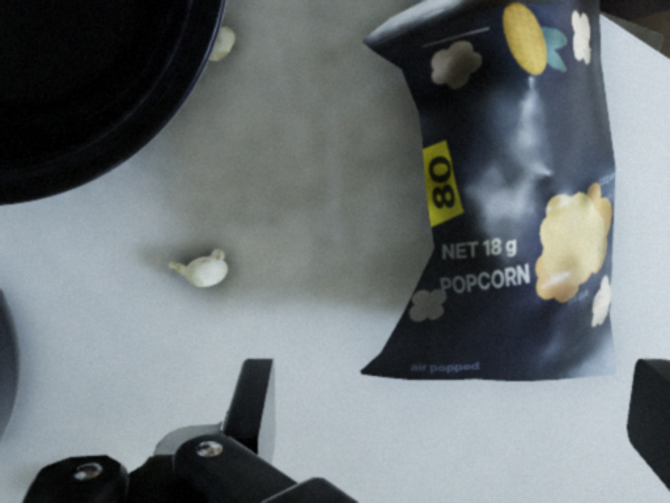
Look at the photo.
Seen from the camera, of pixel x=203, y=339 and pixel x=467, y=81 the further one is pixel x=203, y=339.
Seen from the camera, of the popcorn bag at x=505, y=127 and pixel x=59, y=376 the further one is pixel x=59, y=376.
Seen from the camera, of pixel x=317, y=214 and pixel x=423, y=126 the further one is pixel x=317, y=214.
The depth of pixel x=299, y=147 is 30.0 centimetres.
